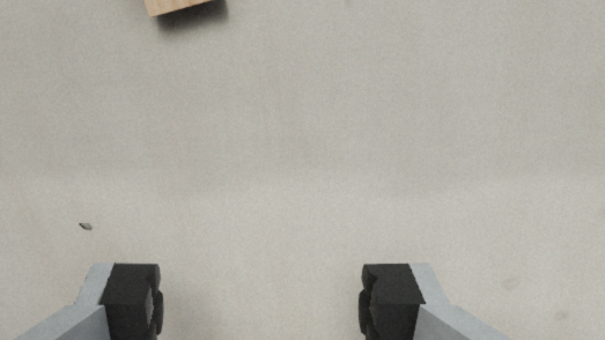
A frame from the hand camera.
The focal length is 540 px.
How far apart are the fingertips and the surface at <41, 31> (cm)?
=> 8.2 cm.
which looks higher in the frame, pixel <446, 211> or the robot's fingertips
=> Pixel <446, 211>.
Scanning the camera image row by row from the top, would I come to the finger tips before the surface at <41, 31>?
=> No.
